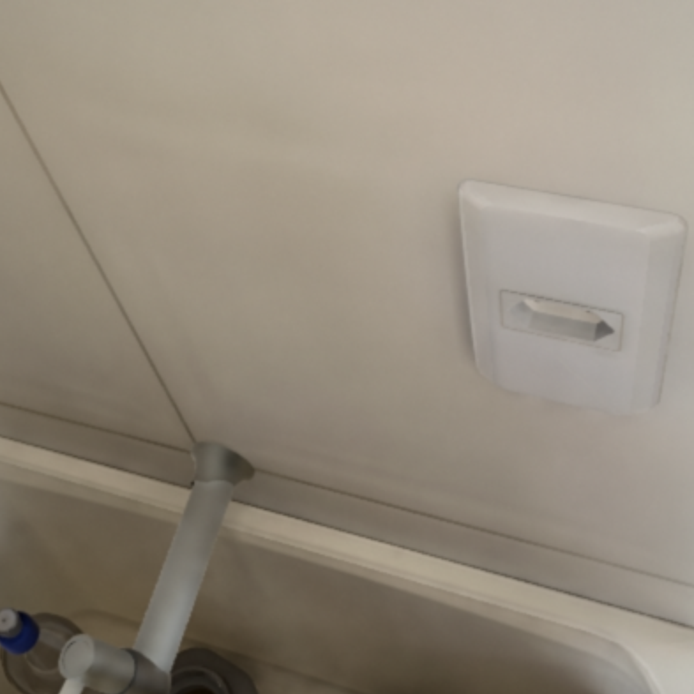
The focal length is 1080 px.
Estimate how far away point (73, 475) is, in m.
0.700
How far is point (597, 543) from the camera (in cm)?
53.4
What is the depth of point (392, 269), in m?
0.400
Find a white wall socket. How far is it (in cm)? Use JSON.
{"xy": [564, 264], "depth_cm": 34.9}
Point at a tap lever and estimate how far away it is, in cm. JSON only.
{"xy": [80, 661], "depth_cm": 50.7}
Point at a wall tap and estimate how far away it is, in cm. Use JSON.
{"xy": [216, 491], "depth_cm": 59.8}
